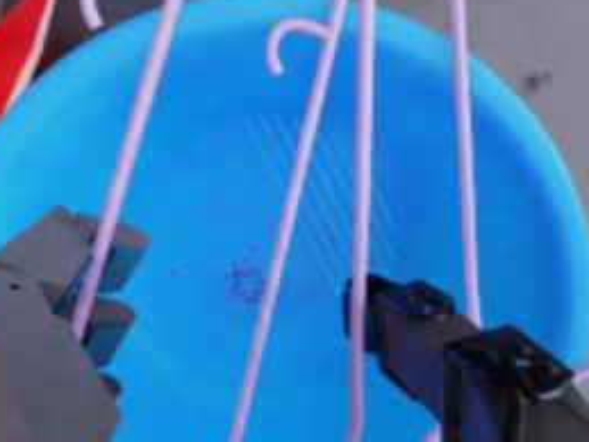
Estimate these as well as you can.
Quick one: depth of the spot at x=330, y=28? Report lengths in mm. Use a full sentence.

Along the camera's viewing axis, the spot at x=330, y=28 is 241 millimetres out.

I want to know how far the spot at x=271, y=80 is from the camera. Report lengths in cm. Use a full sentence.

In camera coordinates, the spot at x=271, y=80 has a depth of 34.9 centimetres.

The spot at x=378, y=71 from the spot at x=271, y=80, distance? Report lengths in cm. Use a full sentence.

The distance of the spot at x=378, y=71 from the spot at x=271, y=80 is about 8.8 centimetres.

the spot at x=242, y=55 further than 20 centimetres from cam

yes

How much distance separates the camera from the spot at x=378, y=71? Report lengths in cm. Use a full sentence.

From the lens, the spot at x=378, y=71 is about 28.6 centimetres away.

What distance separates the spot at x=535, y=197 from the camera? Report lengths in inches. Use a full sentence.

The spot at x=535, y=197 sits 11.5 inches from the camera.

